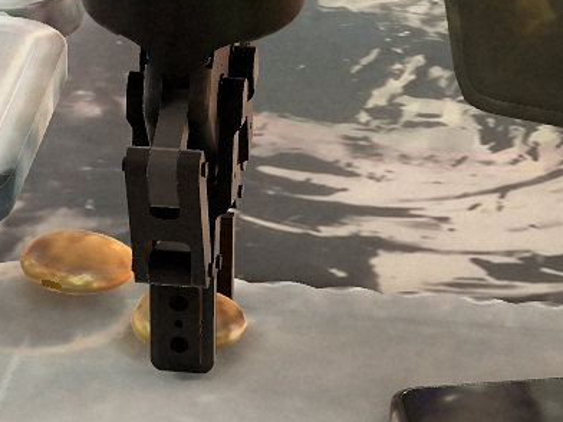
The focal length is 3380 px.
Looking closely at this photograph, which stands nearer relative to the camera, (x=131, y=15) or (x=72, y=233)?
(x=131, y=15)

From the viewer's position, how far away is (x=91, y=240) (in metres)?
1.214

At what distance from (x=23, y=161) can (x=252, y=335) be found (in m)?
0.101

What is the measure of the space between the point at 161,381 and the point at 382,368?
0.077 m

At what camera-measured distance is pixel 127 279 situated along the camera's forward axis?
120.7cm

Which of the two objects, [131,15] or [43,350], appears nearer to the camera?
[131,15]

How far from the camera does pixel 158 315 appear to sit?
1142 millimetres

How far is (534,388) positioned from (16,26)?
25.7 centimetres

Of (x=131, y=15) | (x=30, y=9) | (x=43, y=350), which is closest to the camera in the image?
(x=131, y=15)

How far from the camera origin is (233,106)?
1.117 meters

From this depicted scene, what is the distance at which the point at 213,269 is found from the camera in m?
1.117

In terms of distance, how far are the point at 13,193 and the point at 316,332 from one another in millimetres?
120

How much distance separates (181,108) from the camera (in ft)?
3.597

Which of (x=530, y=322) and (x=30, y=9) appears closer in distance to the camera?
(x=530, y=322)

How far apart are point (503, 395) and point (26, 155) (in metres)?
0.187

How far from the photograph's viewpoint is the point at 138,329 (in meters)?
1.168

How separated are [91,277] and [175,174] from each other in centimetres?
12.9

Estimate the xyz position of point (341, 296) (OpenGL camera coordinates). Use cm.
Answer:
(2.1, -3.1, -120.9)

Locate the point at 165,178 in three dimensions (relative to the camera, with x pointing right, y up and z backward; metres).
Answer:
(-0.037, 0.010, -1.080)

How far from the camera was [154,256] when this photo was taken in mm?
1115

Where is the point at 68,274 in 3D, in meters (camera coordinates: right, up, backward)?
(-0.076, -0.023, -1.197)

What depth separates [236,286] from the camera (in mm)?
1215

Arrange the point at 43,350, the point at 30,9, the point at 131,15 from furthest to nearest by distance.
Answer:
the point at 30,9 > the point at 43,350 > the point at 131,15
